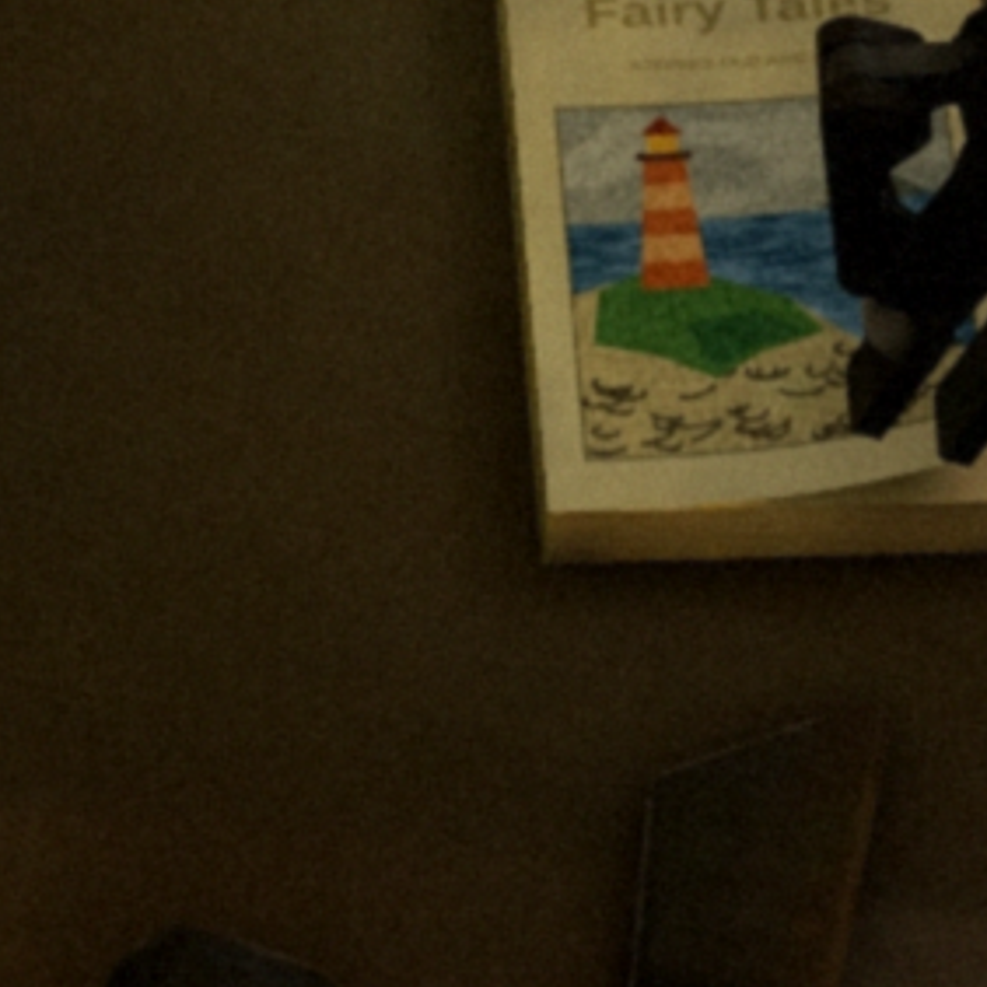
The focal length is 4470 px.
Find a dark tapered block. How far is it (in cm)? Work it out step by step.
Position in the image: (712, 964)
Endpoints: (644, 845), (857, 887)
Apparent span = sqrt((857 - 644)^2 + (887 - 845)^2) = 217 px
Real span ≈ 5.1 cm
Distance = focal length * real span / apparent span = 4470 * 5.1 / 217 = 105.1 cm
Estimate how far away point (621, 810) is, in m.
1.068
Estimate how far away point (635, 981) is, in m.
1.030
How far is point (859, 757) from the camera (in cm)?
106.5
